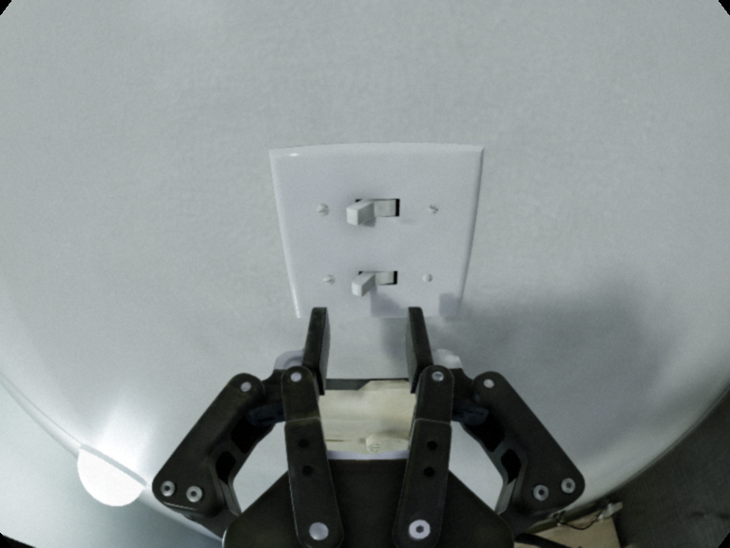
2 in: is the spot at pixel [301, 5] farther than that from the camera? yep
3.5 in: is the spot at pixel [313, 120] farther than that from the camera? yep
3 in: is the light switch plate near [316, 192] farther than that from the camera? yep
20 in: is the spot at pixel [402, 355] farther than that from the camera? nope
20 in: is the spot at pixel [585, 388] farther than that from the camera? nope
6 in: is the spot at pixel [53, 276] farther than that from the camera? yep
